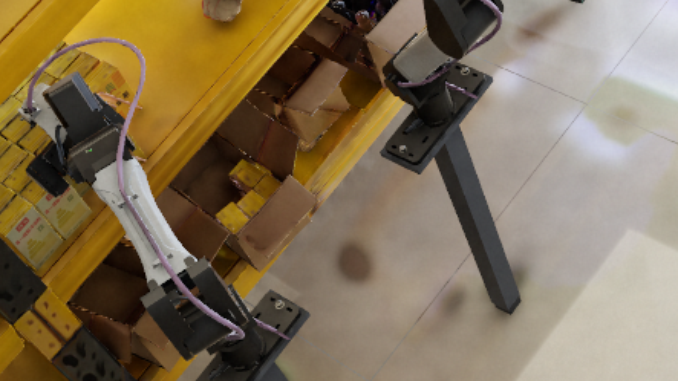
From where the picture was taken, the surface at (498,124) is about 2.81 m away.
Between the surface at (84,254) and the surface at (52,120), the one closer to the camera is the surface at (52,120).
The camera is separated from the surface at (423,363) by 2.53 m.
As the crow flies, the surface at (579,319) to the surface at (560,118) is 0.50 m.
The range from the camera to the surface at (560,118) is 2.77 m.
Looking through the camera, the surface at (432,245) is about 2.68 m away.
